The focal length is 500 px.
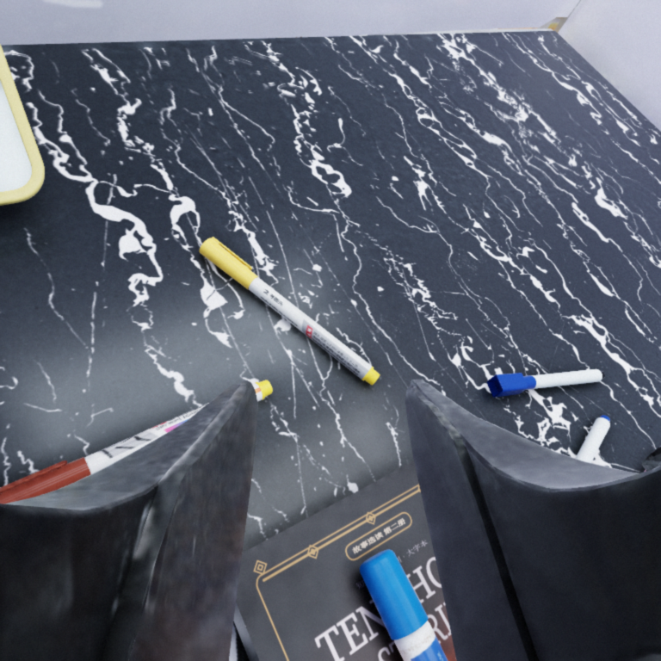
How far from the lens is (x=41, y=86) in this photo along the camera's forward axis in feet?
1.174

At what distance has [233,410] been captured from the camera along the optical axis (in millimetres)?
117

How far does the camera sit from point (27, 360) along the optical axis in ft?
0.847

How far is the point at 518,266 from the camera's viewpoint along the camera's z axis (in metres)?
0.429

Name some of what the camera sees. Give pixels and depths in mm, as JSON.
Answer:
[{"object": "white marker", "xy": [570, 377], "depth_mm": 366}, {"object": "dark blue cap", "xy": [508, 387], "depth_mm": 338}, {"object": "large blue cap", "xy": [392, 599], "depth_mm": 216}, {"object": "yellow cap", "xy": [229, 264], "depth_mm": 318}, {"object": "white pen", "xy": [336, 347], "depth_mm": 313}]

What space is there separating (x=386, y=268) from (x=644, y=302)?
0.263m

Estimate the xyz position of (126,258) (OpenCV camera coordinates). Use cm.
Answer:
(-12.5, -4.4, 30.8)

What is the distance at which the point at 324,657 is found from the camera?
0.700 ft

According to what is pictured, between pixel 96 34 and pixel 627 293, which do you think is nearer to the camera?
pixel 96 34

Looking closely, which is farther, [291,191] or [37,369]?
[291,191]

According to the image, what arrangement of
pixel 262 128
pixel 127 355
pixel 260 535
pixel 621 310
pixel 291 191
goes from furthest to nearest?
pixel 621 310 → pixel 262 128 → pixel 291 191 → pixel 127 355 → pixel 260 535

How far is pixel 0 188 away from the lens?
27.2 cm

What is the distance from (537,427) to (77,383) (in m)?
0.290

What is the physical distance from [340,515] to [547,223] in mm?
363

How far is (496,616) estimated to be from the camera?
0.078 meters

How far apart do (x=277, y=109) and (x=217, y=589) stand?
411 mm

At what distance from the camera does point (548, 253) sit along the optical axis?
0.453 metres

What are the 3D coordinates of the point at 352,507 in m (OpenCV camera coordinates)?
(0.011, 0.089, 0.251)
